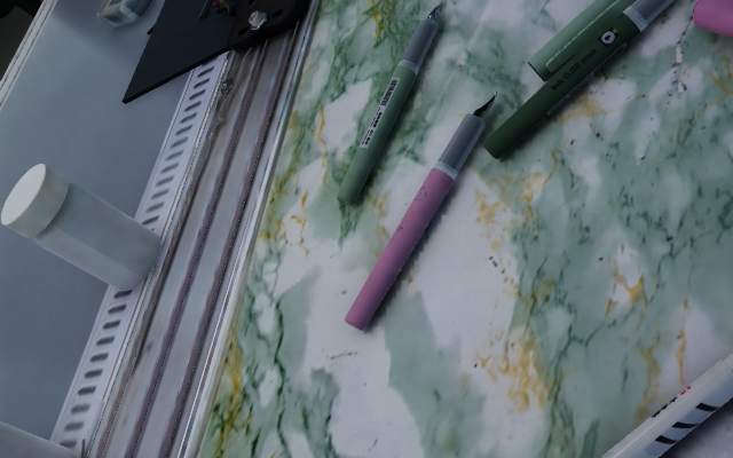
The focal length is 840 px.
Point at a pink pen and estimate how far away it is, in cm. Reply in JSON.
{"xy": [408, 235], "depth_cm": 37.1}
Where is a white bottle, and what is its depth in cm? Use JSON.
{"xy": [94, 239], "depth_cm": 49.8}
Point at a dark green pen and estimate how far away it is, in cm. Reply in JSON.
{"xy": [592, 56], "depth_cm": 35.1}
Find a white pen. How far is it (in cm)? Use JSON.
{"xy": [664, 423], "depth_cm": 25.0}
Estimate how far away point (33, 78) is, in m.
0.931
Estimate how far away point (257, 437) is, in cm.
38.3
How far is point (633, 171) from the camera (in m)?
0.319
